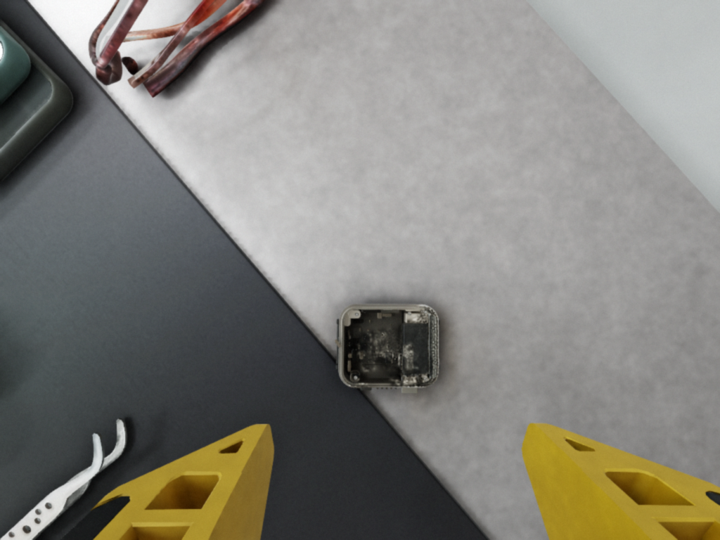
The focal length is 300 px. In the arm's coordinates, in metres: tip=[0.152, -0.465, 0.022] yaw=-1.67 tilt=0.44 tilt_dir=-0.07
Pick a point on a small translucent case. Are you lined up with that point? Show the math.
Small translucent case: pixel (362, 342)
Going straight down, the gripper lands at: (388, 383)
Gap right in the picture ≈ -0.012 m
Gap up in the picture ≈ 0.017 m
Picture right, in the arm's axes = (cos(yaw), sin(yaw)) = (cos(-1.67), sin(-1.67)) = (-0.099, -0.995)
Picture up, in the arm's axes = (-sin(yaw), cos(yaw)) = (0.995, -0.099)
Move = gap right × picture right + gap up × picture up = -0.012 × (-0.099, -0.995) + 0.017 × (0.995, -0.099) = (0.018, 0.010) m
New position = tip + move = (0.152, -0.465) + (0.018, 0.010) = (0.170, -0.455) m
Length of the move = √(0.018² + 0.010²) = 0.021 m
Lined up (within 0.02 m)? 0.021 ≥ 0.02, so no
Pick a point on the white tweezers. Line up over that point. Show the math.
White tweezers: pixel (65, 491)
Going straight down, the gripper lands at: (388, 383)
Gap right in the picture ≈ -0.137 m
Gap up in the picture ≈ -0.045 m
Picture right, in the arm's axes = (cos(yaw), sin(yaw)) = (cos(-1.67), sin(-1.67)) = (-0.099, -0.995)
Picture up, in the arm's axes = (-sin(yaw), cos(yaw)) = (0.995, -0.099)
Move = gap right × picture right + gap up × picture up = -0.137 × (-0.099, -0.995) + (-0.045) × (0.995, -0.099) = (-0.031, 0.141) m
New position = tip + move = (0.152, -0.465) + (-0.031, 0.141) = (0.121, -0.324) m
Length of the move = √((-0.031)² + 0.141²) = 0.144 m
Already lined up (within 0.02 m)? 0.144 ≥ 0.02, so no
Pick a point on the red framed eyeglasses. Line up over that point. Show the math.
Red framed eyeglasses: pixel (106, 31)
Going straight down, the gripper lands at: (388, 383)
Gap right in the picture ≈ -0.119 m
Gap up in the picture ≈ 0.148 m
Picture right, in the arm's axes = (cos(yaw), sin(yaw)) = (cos(-1.67), sin(-1.67)) = (-0.099, -0.995)
Picture up, in the arm's axes = (-sin(yaw), cos(yaw)) = (0.995, -0.099)
Move = gap right × picture right + gap up × picture up = -0.119 × (-0.099, -0.995) + 0.148 × (0.995, -0.099) = (0.159, 0.104) m
New position = tip + move = (0.152, -0.465) + (0.159, 0.104) = (0.311, -0.361) m
Length of the move = √(0.159² + 0.104²) = 0.190 m
Already lined up (within 0.02 m)? 0.190 ≥ 0.02, so no
